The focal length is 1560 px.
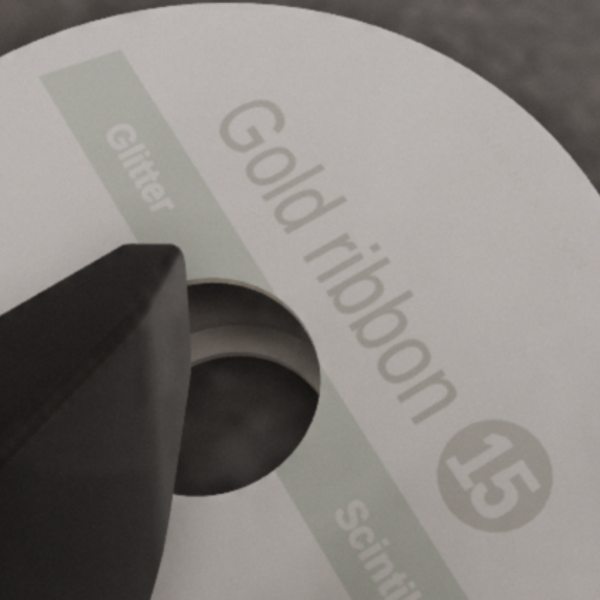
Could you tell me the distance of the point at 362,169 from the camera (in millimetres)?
150

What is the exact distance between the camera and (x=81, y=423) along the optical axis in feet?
0.279

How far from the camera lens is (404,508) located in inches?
5.35

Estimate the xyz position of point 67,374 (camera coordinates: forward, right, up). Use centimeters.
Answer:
(8.4, -1.2, -0.4)

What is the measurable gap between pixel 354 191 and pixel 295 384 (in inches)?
0.95

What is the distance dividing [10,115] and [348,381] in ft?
0.142

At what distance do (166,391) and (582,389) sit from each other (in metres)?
0.050

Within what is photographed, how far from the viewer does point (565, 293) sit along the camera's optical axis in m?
0.143

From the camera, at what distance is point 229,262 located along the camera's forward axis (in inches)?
5.77

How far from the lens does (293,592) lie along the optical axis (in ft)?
0.438

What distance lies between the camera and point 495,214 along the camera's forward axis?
0.482 ft

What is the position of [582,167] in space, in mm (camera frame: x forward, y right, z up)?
(171, 31, 15)

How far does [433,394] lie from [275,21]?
1.69 inches

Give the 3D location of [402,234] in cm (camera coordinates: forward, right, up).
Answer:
(14.7, 1.0, 0.6)

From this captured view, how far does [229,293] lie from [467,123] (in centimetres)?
2.9

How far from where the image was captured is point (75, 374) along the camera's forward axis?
84 millimetres

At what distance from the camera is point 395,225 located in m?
0.147

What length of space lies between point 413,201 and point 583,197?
0.64 inches
